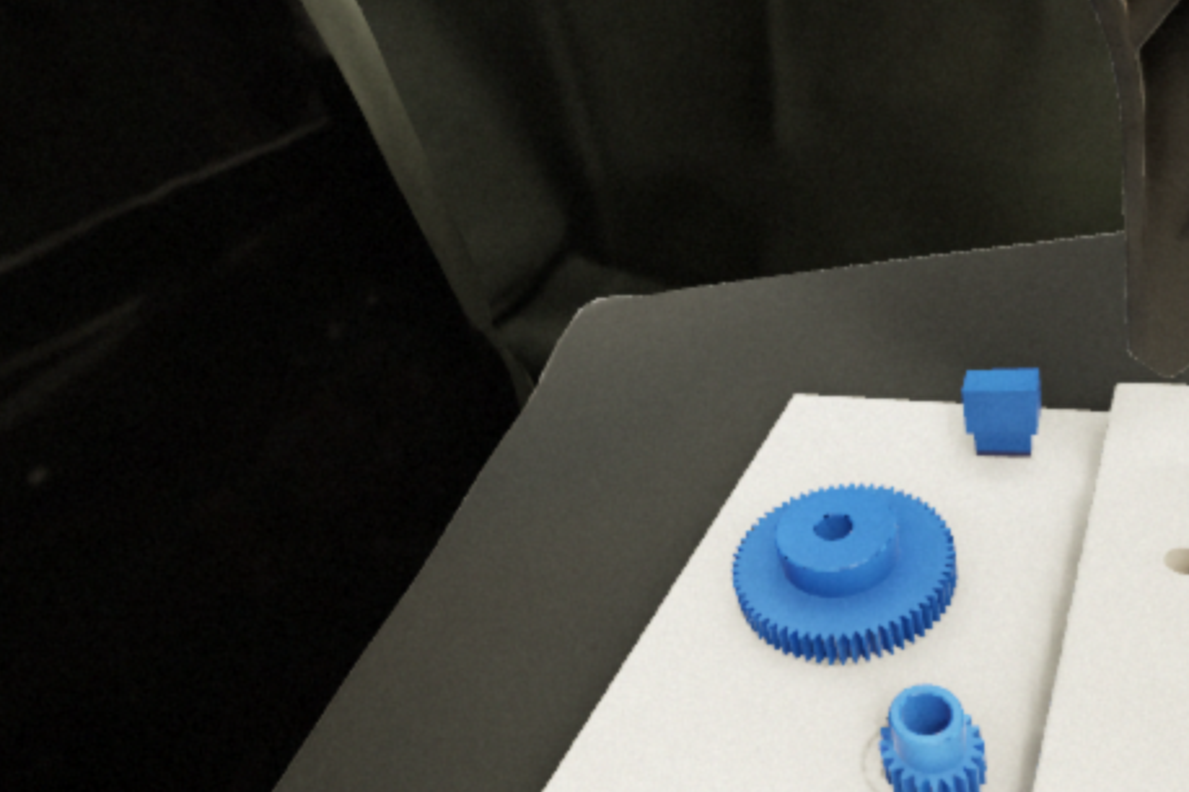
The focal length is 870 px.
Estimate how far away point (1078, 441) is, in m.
0.272
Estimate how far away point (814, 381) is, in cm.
35.0
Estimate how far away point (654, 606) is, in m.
0.270
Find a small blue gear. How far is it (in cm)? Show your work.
Pixel: (918, 757)
Endpoints: (881, 759), (984, 738)
Size in pixels = sqrt((984 - 881)^2 + (759 - 738)^2) = 105 px
Actual size ≈ 2.2 cm
Depth = focal length * actual size / size in pixels = 870 * 2.2 / 105 = 18.2 cm
